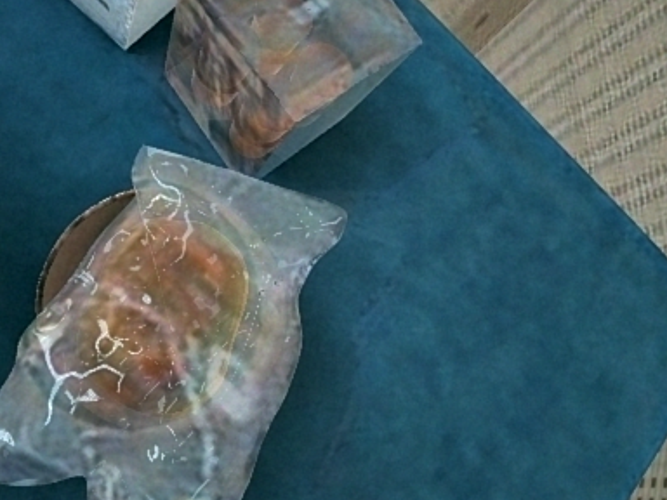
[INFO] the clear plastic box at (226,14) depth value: 37.0 centimetres
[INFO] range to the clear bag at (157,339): 34.2 centimetres
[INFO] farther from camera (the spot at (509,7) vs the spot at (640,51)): the spot at (509,7)
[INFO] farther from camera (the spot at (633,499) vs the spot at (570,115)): the spot at (570,115)
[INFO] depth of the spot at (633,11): 99.6 centimetres
